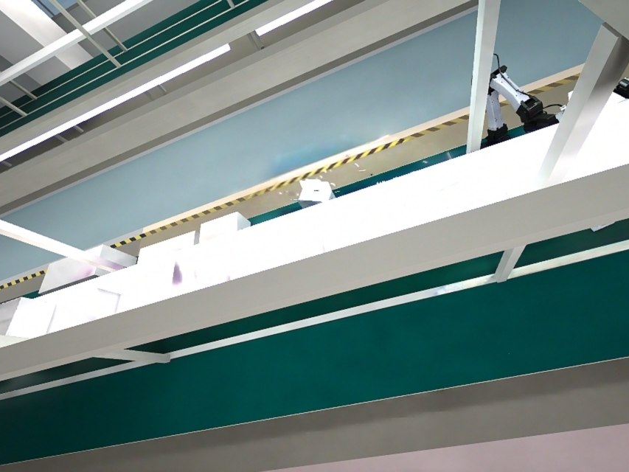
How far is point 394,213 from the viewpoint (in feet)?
3.61

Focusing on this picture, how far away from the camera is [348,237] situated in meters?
1.14

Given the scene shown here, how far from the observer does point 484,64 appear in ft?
2.65

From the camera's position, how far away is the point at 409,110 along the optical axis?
9.352 feet

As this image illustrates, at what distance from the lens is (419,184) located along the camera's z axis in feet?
3.65

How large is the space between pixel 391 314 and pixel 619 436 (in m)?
1.33

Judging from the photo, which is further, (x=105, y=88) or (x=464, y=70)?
(x=464, y=70)

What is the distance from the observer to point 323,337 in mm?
1464

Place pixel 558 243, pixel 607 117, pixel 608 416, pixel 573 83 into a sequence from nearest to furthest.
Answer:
pixel 607 117 < pixel 558 243 < pixel 608 416 < pixel 573 83

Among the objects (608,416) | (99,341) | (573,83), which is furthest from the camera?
(573,83)

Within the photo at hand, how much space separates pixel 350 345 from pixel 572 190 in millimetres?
1241

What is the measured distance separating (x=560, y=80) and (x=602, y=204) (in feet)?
10.00

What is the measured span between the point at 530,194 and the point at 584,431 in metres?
1.92

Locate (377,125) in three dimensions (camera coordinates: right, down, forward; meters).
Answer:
(0.664, -1.130, 2.927)

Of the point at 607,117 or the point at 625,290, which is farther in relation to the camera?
the point at 625,290

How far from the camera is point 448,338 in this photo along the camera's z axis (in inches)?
48.68

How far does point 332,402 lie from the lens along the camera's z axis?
1.32m

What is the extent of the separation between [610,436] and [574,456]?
0.691 ft

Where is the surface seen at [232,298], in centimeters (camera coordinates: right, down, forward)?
(-11.3, 8.8, 41.8)

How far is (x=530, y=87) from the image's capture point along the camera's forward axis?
2429mm

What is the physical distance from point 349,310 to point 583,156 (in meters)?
1.13

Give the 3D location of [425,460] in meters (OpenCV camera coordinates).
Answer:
(0.650, 1.298, 1.626)

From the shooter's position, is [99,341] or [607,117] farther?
[607,117]
